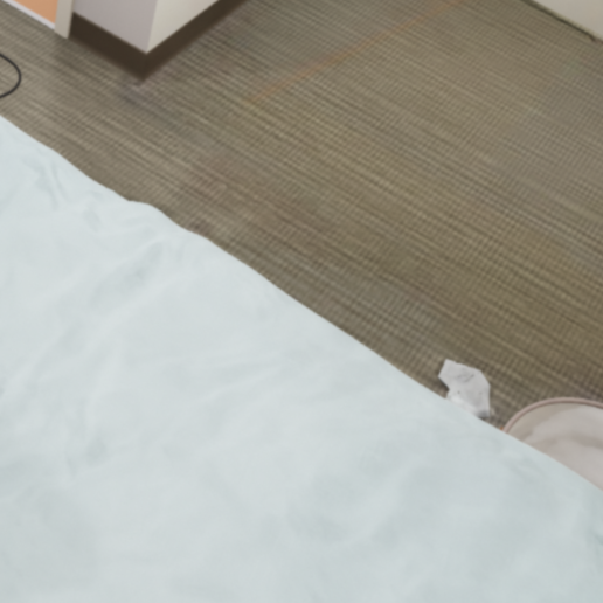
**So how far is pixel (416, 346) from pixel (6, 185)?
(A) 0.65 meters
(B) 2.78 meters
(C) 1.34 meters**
C

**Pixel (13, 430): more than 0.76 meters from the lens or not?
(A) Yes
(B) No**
A

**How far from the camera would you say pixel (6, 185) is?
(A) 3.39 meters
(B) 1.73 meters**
B

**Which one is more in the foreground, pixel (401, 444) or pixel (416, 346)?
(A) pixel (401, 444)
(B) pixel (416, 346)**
A

